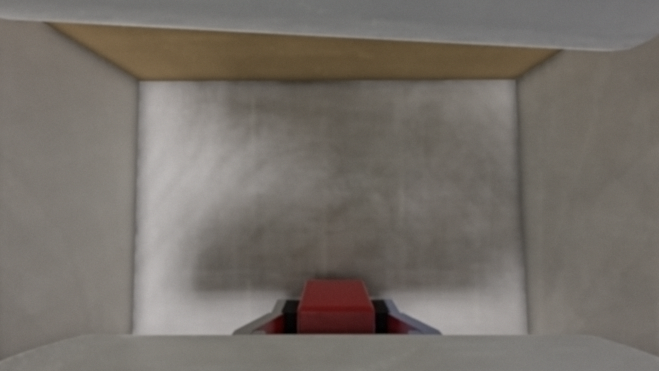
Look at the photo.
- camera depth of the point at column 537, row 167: 13.9 cm
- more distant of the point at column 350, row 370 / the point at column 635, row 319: the point at column 635, row 319
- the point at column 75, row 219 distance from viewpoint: 11.2 cm
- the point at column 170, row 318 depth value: 14.5 cm
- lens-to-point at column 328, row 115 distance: 15.2 cm
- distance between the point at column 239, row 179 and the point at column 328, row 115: 7.6 cm
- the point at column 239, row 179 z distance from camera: 15.0 cm
